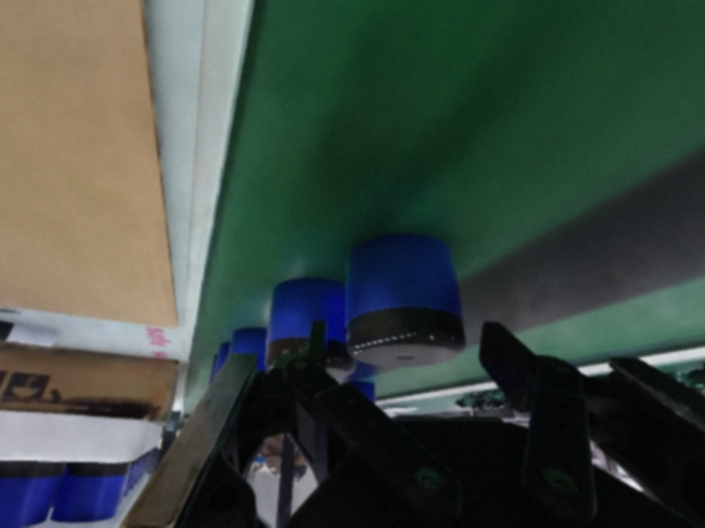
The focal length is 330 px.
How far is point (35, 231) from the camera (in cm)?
14.1
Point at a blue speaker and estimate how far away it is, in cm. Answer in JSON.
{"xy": [388, 321], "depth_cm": 14.4}
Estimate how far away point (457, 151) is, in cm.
11.8
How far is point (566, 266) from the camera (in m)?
0.189
